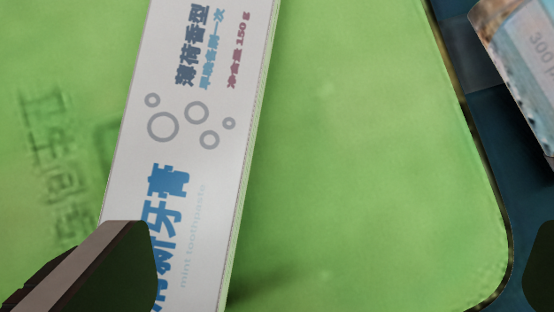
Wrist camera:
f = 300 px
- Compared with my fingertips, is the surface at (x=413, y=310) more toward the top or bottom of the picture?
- The surface at (x=413, y=310) is closer to the bottom edge than the fingertips.
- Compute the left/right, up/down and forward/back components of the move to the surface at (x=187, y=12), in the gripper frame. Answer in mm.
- The TCP reaches the surface at (x=187, y=12) after a tool-frame translation of 58 mm to the left, 59 mm up and 93 mm forward.
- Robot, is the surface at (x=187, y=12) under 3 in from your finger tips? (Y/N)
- N
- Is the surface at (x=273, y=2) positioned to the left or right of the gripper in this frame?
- Left.
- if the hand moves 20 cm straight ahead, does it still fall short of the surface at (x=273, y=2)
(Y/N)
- N
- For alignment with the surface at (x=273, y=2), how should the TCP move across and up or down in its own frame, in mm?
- You'd move 19 mm to the left and 64 mm up.
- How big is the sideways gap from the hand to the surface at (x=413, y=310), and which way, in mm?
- Approximately 61 mm to the right.
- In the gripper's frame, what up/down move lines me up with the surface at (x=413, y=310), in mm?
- The gripper's vertical error to the surface at (x=413, y=310), expressed in its own frame, is 97 mm down.
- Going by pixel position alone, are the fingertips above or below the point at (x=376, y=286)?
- The fingertips appear above the point at (x=376, y=286) in the photo.
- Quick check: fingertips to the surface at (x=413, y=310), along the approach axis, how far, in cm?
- 7 cm.
